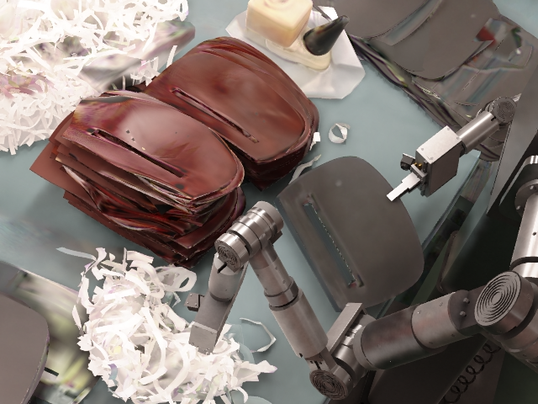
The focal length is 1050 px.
<question>From this photo, how wide is the dark grey panel at (389, 257), in m? Just the number.</question>
<answer>0.22</answer>
<question>Kindly provide the distance between the dark grey panel at (389, 257) and the reddish-brown panel at (252, 98). (in m) Just the number.</question>
<answer>0.43</answer>
